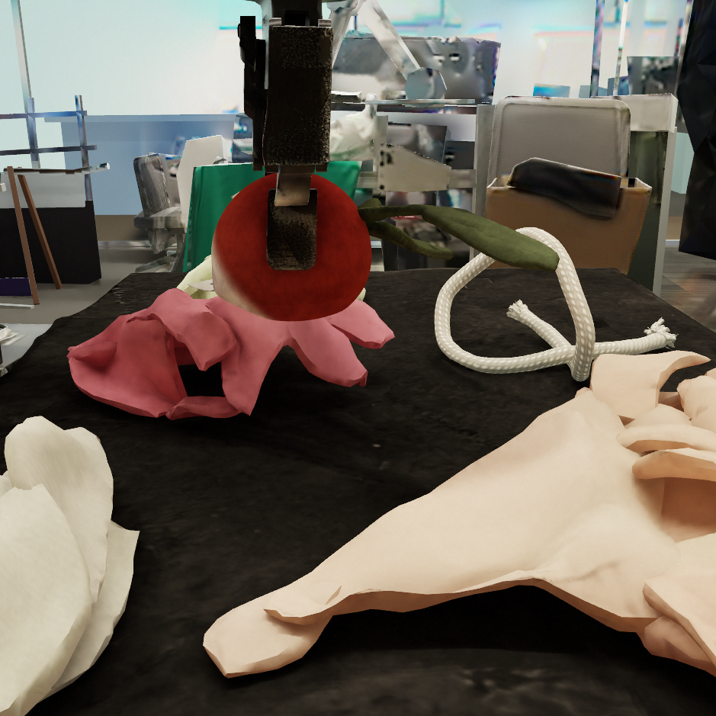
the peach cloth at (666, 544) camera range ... 32 centimeters
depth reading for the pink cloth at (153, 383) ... 55 centimeters
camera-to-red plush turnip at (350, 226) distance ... 39 centimeters
